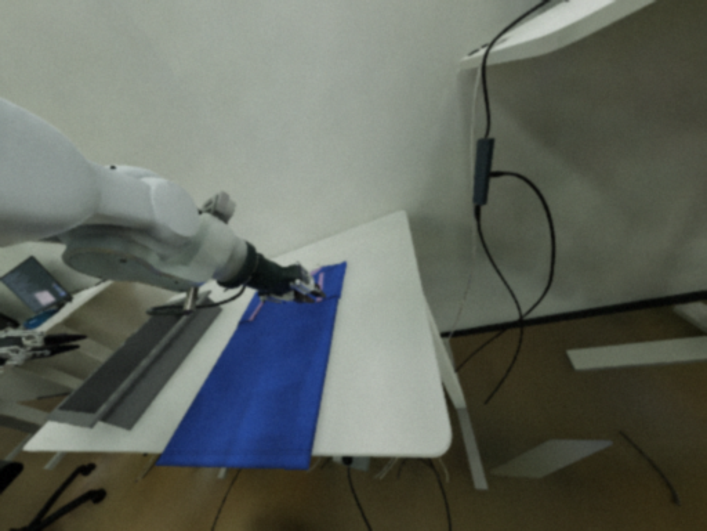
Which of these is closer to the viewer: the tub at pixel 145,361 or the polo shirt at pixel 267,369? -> the polo shirt
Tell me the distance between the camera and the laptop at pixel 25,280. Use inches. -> 41.4 in
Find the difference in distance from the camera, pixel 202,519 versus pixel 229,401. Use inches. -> 22.1 in
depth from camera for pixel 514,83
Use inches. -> 19.1 in
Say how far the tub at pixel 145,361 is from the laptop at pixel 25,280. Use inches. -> 47.6 in
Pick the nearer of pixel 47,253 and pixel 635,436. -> pixel 635,436
